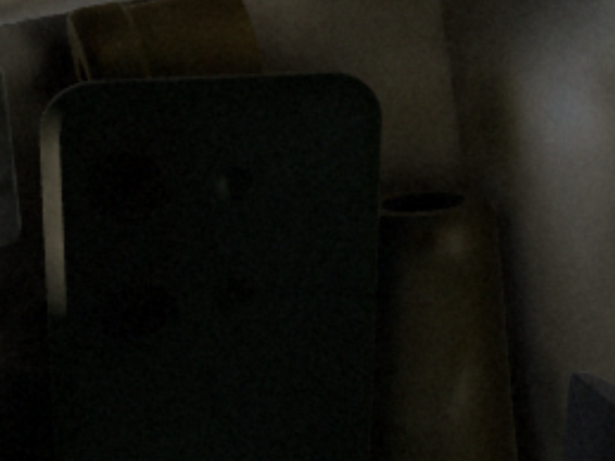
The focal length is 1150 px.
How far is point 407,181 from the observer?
1.112ft

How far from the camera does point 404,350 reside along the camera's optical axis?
1.016ft

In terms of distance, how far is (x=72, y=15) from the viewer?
0.28 metres

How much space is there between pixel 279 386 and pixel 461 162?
0.09 meters

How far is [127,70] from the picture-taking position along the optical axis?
0.906ft

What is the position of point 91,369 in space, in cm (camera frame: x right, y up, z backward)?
(-5.4, -3.4, -28.7)

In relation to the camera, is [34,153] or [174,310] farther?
[34,153]

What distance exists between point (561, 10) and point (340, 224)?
7.7 centimetres

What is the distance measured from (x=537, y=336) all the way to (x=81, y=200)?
0.13 meters

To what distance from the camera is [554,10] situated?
254 millimetres

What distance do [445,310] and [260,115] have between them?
7.5 cm

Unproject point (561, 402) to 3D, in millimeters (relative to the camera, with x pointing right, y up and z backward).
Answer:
(66, -45, -307)

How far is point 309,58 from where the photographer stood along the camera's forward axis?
0.32 m

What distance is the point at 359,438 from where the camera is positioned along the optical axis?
0.31m

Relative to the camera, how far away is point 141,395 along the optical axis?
0.29m

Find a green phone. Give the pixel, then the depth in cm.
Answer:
(195, 283), 28.5 cm
